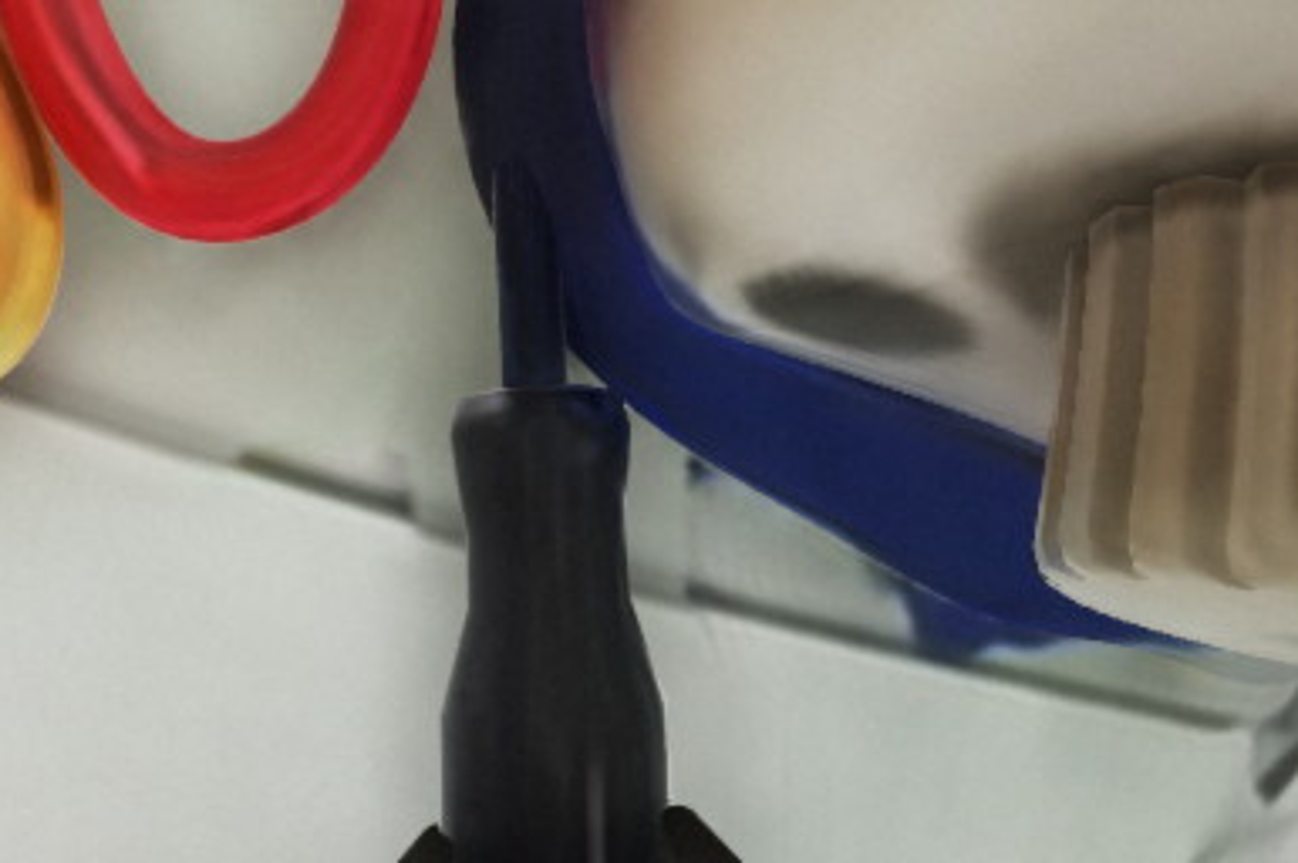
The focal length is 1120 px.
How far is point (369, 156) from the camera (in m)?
0.107
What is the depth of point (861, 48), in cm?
6.1
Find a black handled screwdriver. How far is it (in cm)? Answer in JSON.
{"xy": [537, 618], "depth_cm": 10.1}
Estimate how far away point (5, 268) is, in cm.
9.2
